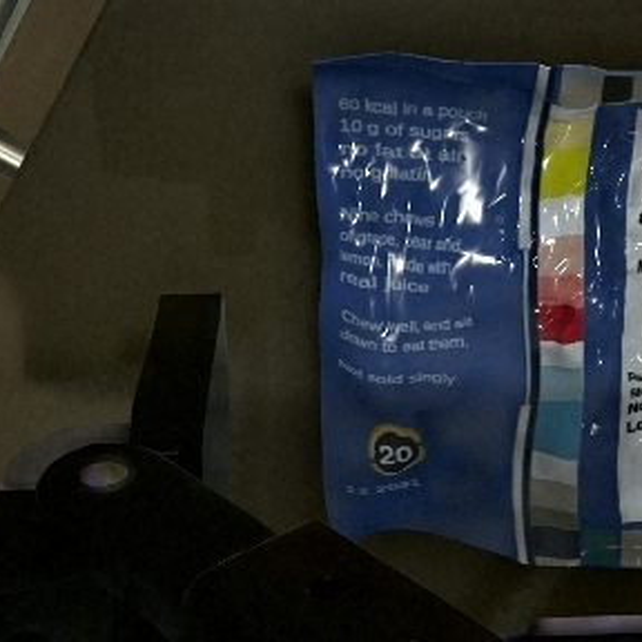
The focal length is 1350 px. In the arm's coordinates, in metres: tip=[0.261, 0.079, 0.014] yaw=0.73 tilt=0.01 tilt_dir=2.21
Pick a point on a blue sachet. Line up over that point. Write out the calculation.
Blue sachet: at (616, 212)
Spot straight below the gripper: (560, 294)
Gap right in the picture ≈ 0.007 m
Gap up in the picture ≈ 0.010 m
Picture right, in the arm's axes = (cos(yaw), sin(yaw)) = (cos(0.73), sin(0.73)) = (0.745, 0.667)
Picture up, in the arm's axes = (-sin(yaw), cos(yaw)) = (-0.667, 0.745)
Move = gap right × picture right + gap up × picture up = 0.007 × (0.745, 0.667) + 0.010 × (-0.667, 0.745) = (-0.001, 0.012) m
New position = tip + move = (0.261, 0.079) + (-0.001, 0.012) = (0.260, 0.091) m
Length of the move = √((-0.001)² + 0.012²) = 0.012 m
Lined up before the move (within 0.02 m)? 0.012 < 0.02, so yes
